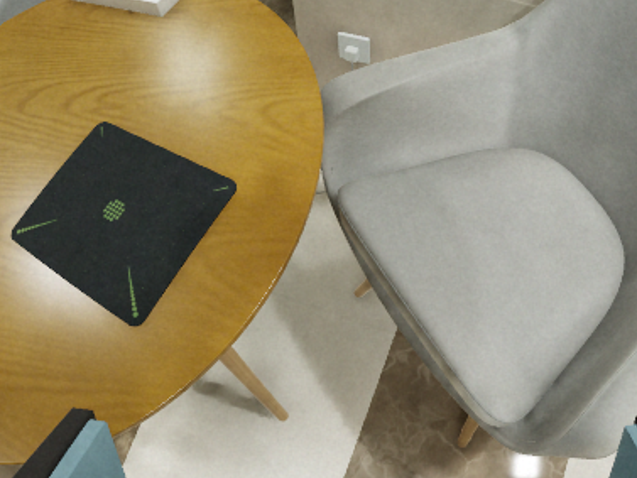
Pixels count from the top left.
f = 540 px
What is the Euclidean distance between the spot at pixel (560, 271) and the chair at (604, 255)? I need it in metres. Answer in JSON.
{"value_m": 0.107}
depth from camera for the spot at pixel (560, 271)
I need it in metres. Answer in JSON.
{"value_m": 0.834}
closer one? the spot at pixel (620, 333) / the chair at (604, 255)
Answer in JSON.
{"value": "spot at pixel (620, 333)"}
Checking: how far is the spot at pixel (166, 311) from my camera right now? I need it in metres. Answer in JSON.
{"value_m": 0.556}
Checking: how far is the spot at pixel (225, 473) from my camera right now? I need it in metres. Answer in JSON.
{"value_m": 1.170}
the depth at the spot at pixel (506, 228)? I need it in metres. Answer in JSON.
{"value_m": 0.871}
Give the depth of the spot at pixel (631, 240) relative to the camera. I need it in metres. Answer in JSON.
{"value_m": 0.863}
